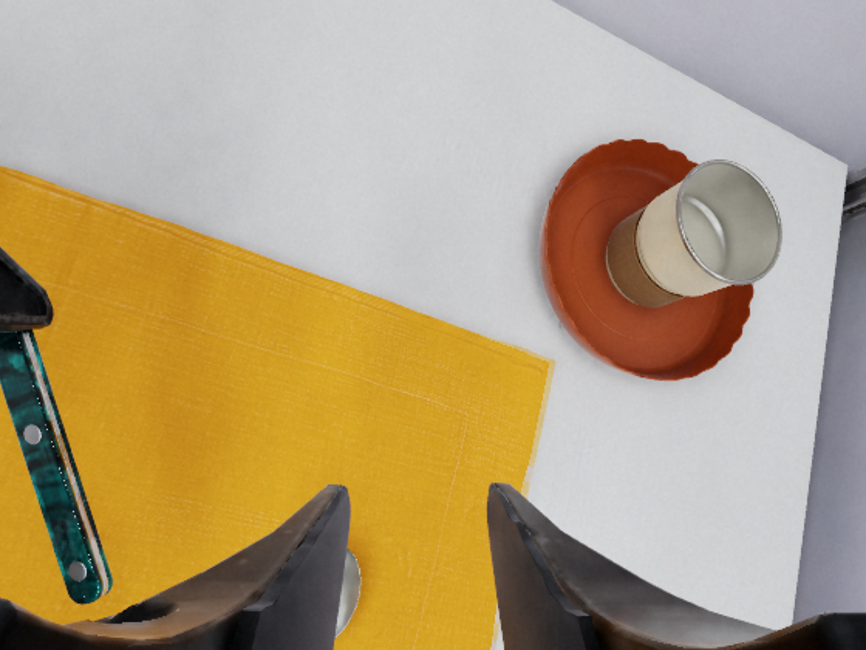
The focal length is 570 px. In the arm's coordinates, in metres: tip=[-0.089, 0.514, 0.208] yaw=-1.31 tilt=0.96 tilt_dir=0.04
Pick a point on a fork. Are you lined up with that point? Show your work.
Fork: pixel (20, 358)
Going straight down, the gripper lands at: (312, 466)
Offset right in the image ≈ -0.109 m
Offset up in the image ≈ 0.035 m
Image right, in the arm's axes = (cos(yaw), sin(yaw)) = (cos(-1.31), sin(-1.31)) = (0.258, -0.966)
Image up, in the arm's axes = (-sin(yaw), cos(yaw)) = (0.966, 0.258)
Move = offset right × image right + offset up × image up = -0.109 × (0.258, -0.966) + 0.035 × (0.966, 0.258) = (0.006, 0.114) m
New position = tip + move = (-0.089, 0.514) + (0.006, 0.114) = (-0.083, 0.628) m
Distance to move = √(0.006² + 0.114²) = 0.114 m
Lined up (within 0.02 m)? 0.114 ≥ 0.02, so no
